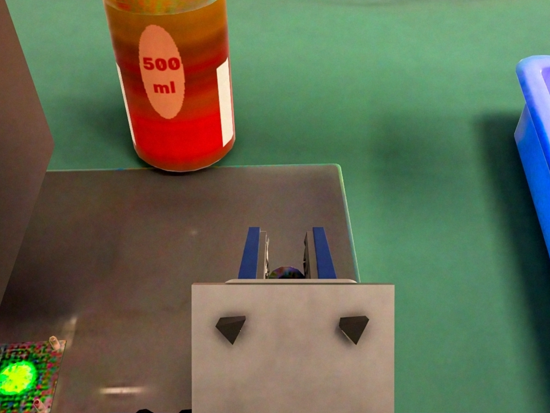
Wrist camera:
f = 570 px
**Question:** i need the depth for the spot at (134,357)
No need to be exact.
**Answer:** Looking through the camera, the spot at (134,357) is about 0.29 m away.

**Question:** Determine the distance from the fixture at (0,397) to the spot at (49,310). No need to be exact.
**Answer:** Going straight from the fixture at (0,397) to the spot at (49,310) covers 0.05 m.

**Question:** Calculate the distance from the spot at (102,175) to the spot at (134,357). No need to be exact.
**Answer:** Straight-line distance, the spot at (102,175) to the spot at (134,357): 0.15 m.

**Question:** Give the 3D distance separating the spot at (78,405) and the drink bottle at (176,97). No need to be exact.
**Answer:** The spot at (78,405) and the drink bottle at (176,97) are 0.18 m apart.

**Question:** The spot at (138,156) is how far from the camera? No need to be exact.
**Answer:** Relative to the camera, the spot at (138,156) sits at a depth of 0.39 m.

**Question:** How far apart, point to point, are the spot at (129,382) and the spot at (138,156)? No need to be exact.
**Answer:** The actual distance between the spot at (129,382) and the spot at (138,156) is close to 0.17 m.

